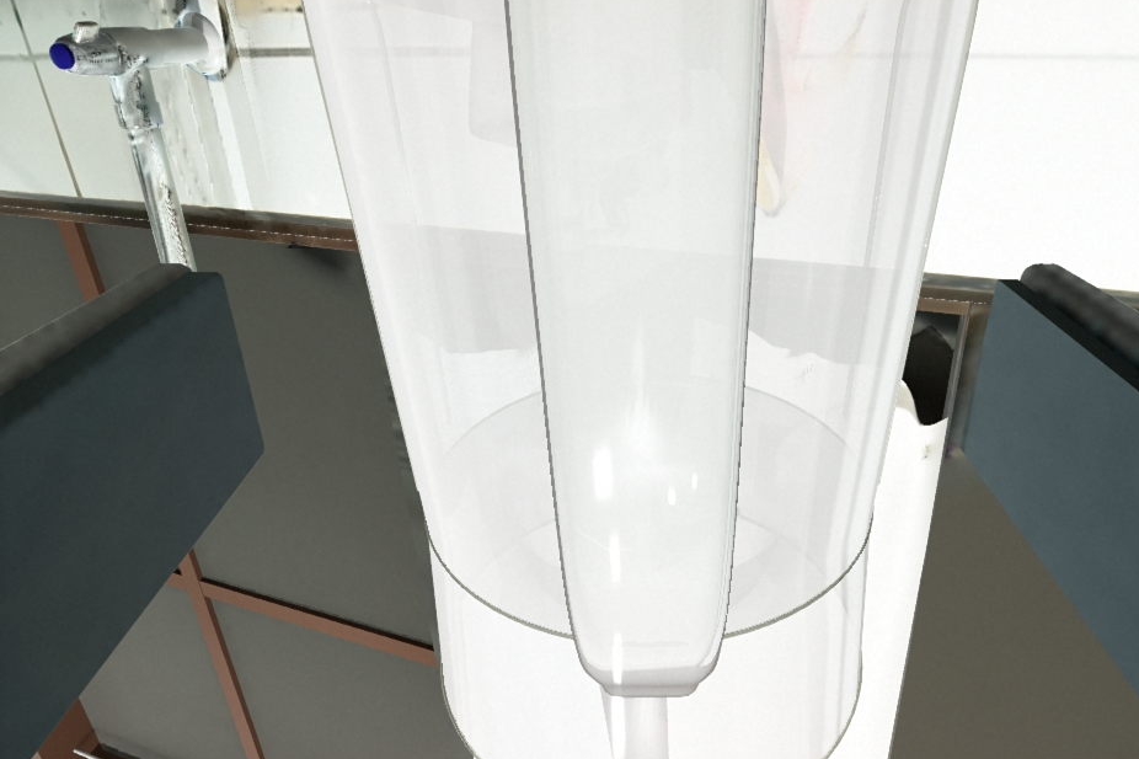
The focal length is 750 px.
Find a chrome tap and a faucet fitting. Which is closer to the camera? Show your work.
Chrome tap: pixel (146, 134), depth: about 49.2 cm
Faucet fitting: pixel (64, 53), depth: about 43.7 cm
Compare the depths: 43.7 < 49.2
Closer to the camera: faucet fitting
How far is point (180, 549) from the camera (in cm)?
6.7
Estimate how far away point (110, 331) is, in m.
0.061
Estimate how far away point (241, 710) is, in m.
1.084
